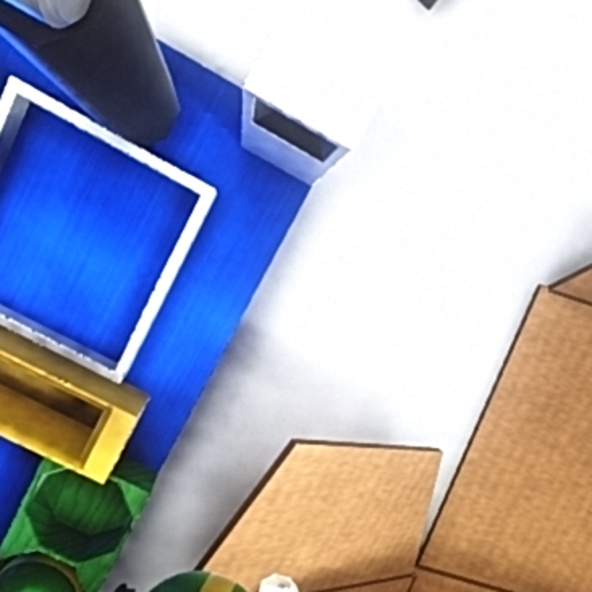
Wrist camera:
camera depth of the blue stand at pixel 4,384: 14 centimetres
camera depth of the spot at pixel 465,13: 18 centimetres
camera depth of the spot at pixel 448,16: 18 centimetres
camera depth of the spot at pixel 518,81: 18 centimetres
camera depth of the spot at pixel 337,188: 18 centimetres
